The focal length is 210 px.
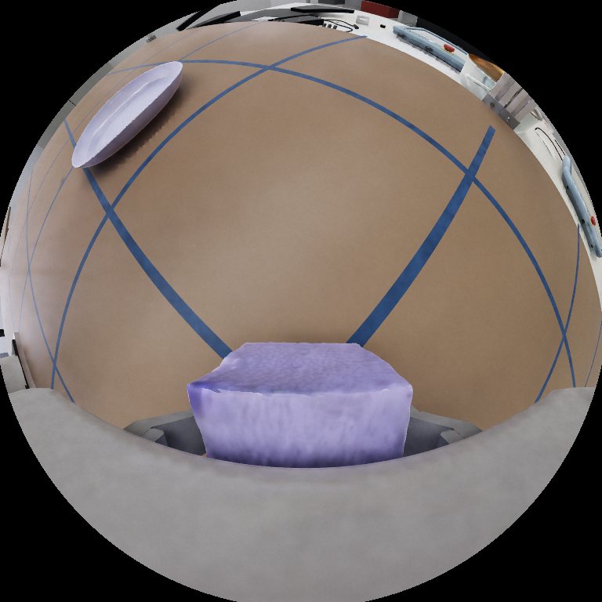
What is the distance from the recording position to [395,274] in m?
0.128

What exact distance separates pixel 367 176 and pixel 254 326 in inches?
5.18

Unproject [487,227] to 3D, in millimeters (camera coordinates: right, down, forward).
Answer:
(161, -63, 124)

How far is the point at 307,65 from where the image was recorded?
0.138 meters

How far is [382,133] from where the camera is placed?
13.1 centimetres

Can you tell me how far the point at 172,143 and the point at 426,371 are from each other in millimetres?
296

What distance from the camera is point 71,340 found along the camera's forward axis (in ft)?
0.463

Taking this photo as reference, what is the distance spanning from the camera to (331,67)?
137 millimetres

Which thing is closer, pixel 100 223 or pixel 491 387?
pixel 491 387

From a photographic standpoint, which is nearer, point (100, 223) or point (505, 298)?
point (505, 298)

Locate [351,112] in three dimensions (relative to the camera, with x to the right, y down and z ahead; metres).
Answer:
(0.045, -0.169, 0.133)

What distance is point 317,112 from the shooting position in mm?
134

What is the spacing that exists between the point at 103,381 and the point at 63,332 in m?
0.109

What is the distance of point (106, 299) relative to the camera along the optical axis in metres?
0.139

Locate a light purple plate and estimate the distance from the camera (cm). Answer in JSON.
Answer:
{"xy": [138, 128], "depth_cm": 12.8}

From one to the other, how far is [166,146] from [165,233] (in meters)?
0.104

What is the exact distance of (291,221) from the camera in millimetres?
132
